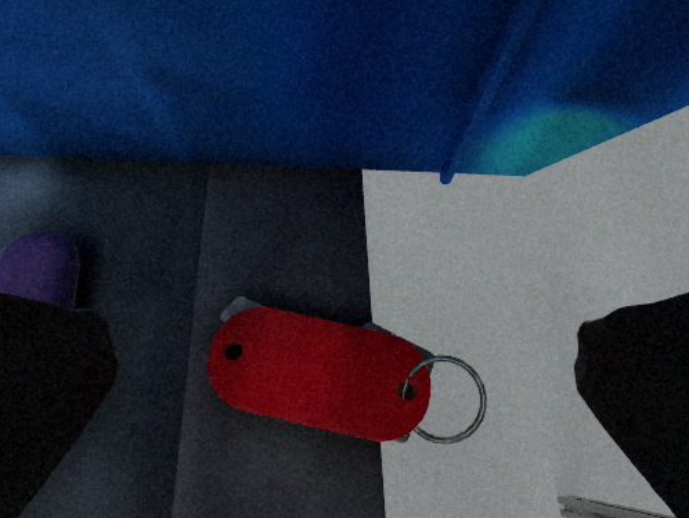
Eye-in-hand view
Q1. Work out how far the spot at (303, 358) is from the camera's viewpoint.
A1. ~4 inches

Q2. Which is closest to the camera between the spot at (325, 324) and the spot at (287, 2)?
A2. the spot at (287, 2)

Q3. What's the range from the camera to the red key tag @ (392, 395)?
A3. ~4 inches

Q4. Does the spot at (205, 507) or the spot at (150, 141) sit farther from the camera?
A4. the spot at (150, 141)

